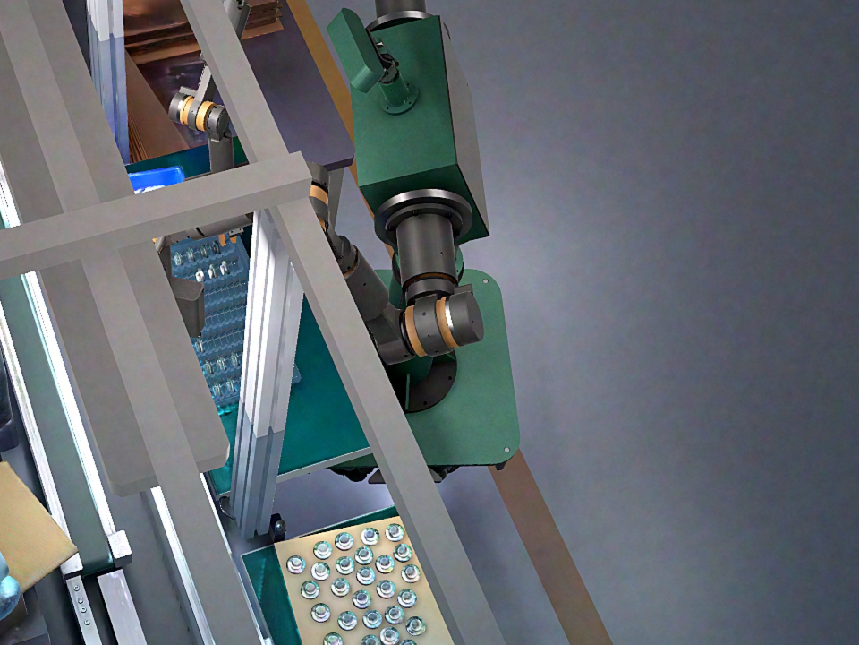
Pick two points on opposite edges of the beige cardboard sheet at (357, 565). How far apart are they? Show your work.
Real size ~ 19.6 cm
Edges: (349, 526), (372, 634)
Size in pixels = sqrt((372 - 349)**2 + (634 - 526)**2) = 110 px
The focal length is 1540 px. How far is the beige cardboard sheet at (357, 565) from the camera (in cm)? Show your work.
Distance = focal length * real size / size in pixels = 1540 * 19.6 / 110 = 274.4 cm
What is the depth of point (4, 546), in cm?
253.2
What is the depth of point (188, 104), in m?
2.645
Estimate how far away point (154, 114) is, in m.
3.294
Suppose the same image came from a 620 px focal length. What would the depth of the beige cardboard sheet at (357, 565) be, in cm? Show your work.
Distance = focal length * real size / size in pixels = 620 * 19.6 / 110 = 110.5 cm
